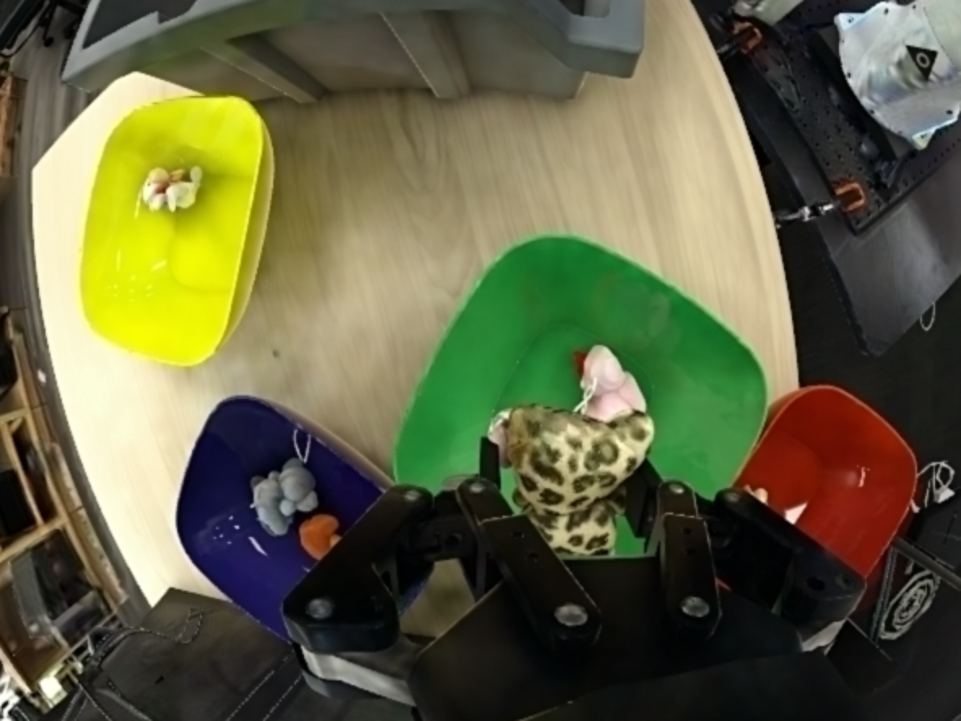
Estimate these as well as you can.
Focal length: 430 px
**What's the vertical misalignment between the gripper heading and the yellow bowl at pixel (187,274), seen in the wrist cam? Measure in cm. Reply in plain English.**
In the gripper's frame, the yellow bowl at pixel (187,274) sits relative to its pointing line, up or down, at 8.3 cm up.

**The yellow bowl at pixel (187,274) — depth? Measure in cm. Reply in plain English.**
The estimated depth of the yellow bowl at pixel (187,274) from the camera is 31.9 cm.

**In the wrist camera, up or down from the end effector centerline, how far is the grey plush toy at pixel (282,500)? Measure in cm. Reply in plain English.**
In the tool frame, the grey plush toy at pixel (282,500)'s up/down displacement from the approach line is 10.1 cm down.

**I'm aiming for the grey plush toy at pixel (282,500): left or right from here? Reply in plain English.**
To grasp the grey plush toy at pixel (282,500), the jaws have to slide left.

**How far does the TCP still need to travel forward to reach the level of the grey plush toy at pixel (282,500)? Measure in cm. Reply in plain English.**
Moving straight along its axis, the tool tip reaches the level of the grey plush toy at pixel (282,500) after 11.7 cm.

**quick check: the yellow bowl at pixel (187,274) left or right of the tool tip
Reply in plain English.**
Relative to my fingers, the yellow bowl at pixel (187,274) is on my left.

